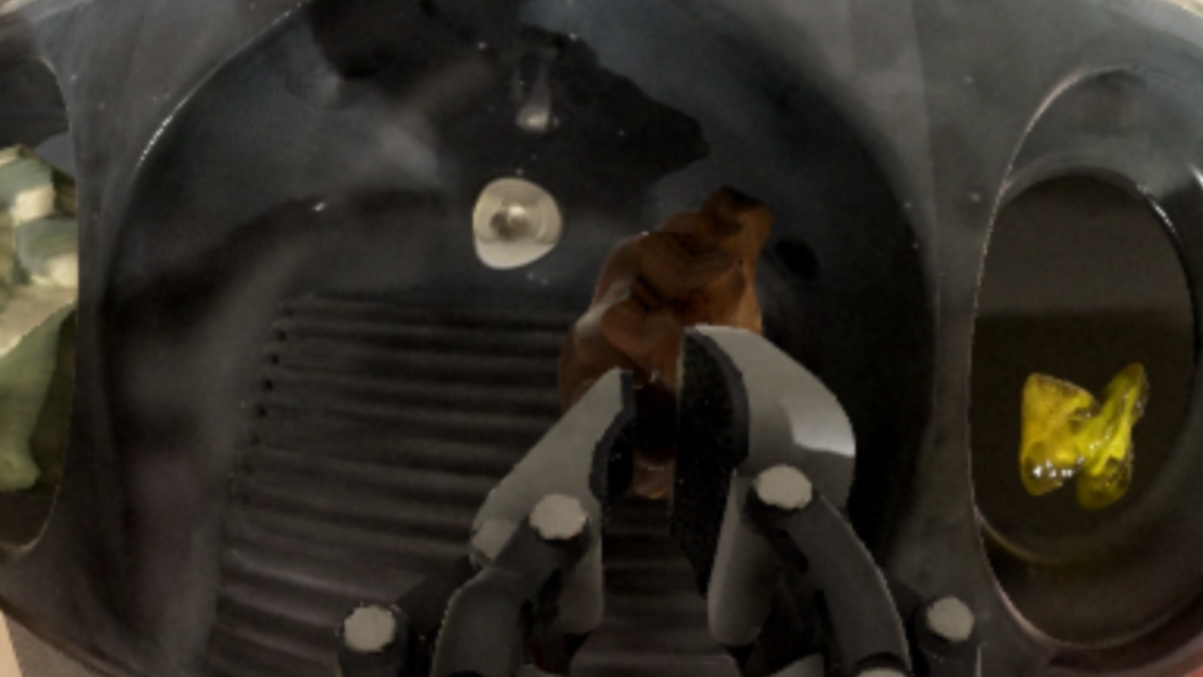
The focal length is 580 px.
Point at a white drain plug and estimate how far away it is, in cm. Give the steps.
Pixel: (531, 220)
Endpoints: (473, 217), (566, 217)
Size in the image = 566 - 473 = 93 px
Actual size: about 6.5 cm
Depth = focal length * actual size / size in the image = 580 * 6.5 / 93 = 40.5 cm
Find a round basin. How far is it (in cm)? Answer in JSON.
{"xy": [79, 98], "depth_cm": 26.1}
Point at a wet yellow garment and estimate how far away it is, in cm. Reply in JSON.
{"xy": [1104, 474], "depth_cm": 34.3}
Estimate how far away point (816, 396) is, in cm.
8.4
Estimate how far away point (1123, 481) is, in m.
0.35
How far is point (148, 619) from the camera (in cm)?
22.7
